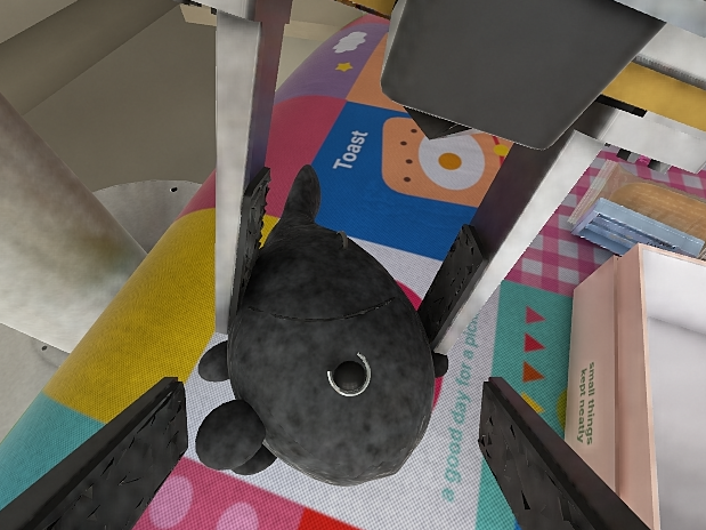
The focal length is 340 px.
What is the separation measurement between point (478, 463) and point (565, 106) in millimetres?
222

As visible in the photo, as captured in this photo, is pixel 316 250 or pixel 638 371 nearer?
pixel 316 250

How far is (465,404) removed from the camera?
22.2 cm

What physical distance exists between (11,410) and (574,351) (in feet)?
2.01

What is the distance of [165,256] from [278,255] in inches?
9.55

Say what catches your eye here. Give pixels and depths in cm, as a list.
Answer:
- dark grey plush toy (327, 395): 8.9 cm
- pale blue small box (602, 224): 28.0 cm

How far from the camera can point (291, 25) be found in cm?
66.6

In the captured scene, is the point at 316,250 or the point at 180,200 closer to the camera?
the point at 316,250

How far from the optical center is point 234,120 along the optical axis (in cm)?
7.5

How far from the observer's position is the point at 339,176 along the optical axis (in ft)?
1.10

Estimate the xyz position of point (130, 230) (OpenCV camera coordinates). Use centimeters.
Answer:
(-37.3, -5.8, 56.9)

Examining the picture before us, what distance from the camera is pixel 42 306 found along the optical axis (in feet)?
1.12

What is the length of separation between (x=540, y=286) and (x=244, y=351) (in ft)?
0.82

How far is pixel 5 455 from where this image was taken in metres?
0.23

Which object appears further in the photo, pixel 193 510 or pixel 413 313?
pixel 193 510

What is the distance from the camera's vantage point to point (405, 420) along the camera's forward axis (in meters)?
0.09

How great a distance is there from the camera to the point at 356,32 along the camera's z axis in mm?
514

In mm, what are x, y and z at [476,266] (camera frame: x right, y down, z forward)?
(36, 1, 98)
